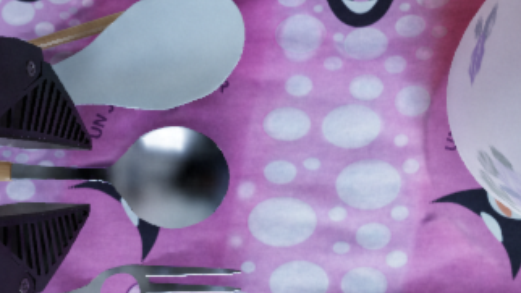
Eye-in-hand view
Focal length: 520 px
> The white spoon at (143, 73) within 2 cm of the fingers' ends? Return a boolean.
false
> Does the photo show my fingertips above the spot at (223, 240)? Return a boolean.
True.
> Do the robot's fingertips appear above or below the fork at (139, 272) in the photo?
The robot's fingertips appear above the fork at (139, 272) in the photo.
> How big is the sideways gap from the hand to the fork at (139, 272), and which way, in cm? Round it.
3 cm right to line up with the fork at (139, 272).
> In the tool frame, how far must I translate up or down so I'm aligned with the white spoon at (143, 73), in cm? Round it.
The up/down move of the end effector in its own frame that lines it up with the white spoon at (143, 73) is 4 cm up.
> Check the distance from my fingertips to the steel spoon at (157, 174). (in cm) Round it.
That's about 4 cm.
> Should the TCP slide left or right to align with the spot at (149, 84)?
Pretty sure it's right.
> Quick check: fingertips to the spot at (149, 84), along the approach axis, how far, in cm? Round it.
1 cm in the pointing direction.
